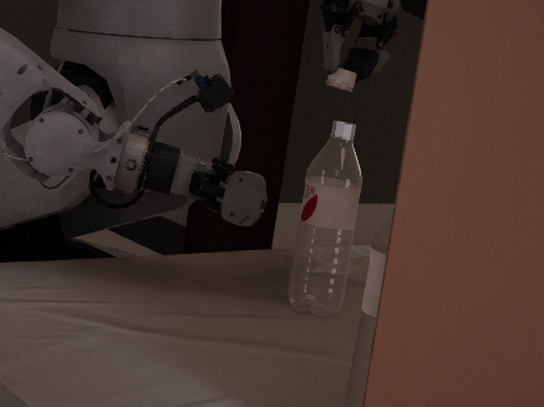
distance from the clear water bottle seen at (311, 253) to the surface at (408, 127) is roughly 458 millimetres
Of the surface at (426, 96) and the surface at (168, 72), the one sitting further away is the surface at (168, 72).
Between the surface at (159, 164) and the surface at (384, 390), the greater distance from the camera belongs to the surface at (159, 164).
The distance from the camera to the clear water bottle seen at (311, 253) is 1210 millimetres.
